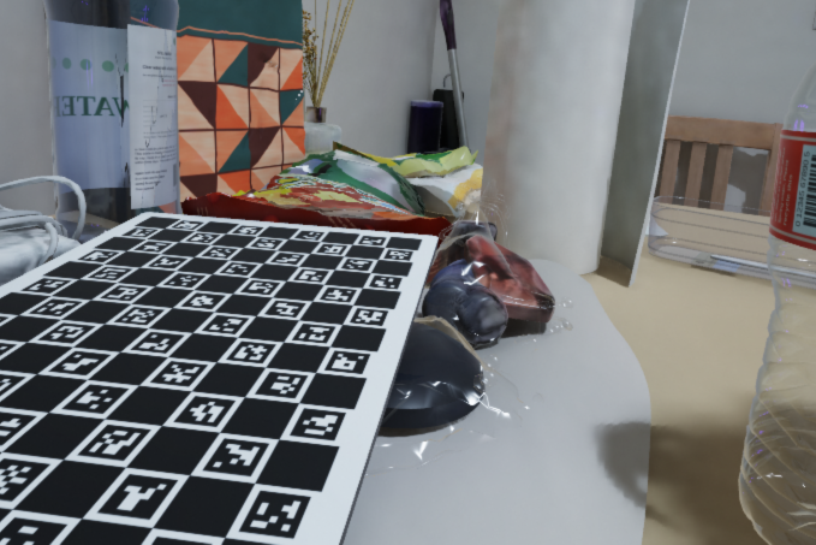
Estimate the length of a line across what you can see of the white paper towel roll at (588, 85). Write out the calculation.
True size ≈ 14.7 cm
Edges: (492, 67), (670, 101)
Apparent size = sqrt((670 - 492)^2 + (101 - 67)^2) = 181 px
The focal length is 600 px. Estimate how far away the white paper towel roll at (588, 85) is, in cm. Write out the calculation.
Depth = focal length * true size / apparent size = 600 * 14.7 / 181 = 48.7 cm
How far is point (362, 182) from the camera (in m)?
0.627
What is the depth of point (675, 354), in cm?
35.9
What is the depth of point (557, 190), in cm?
47.4
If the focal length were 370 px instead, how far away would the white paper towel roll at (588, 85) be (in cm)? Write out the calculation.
Depth = focal length * true size / apparent size = 370 * 14.7 / 181 = 30.0 cm
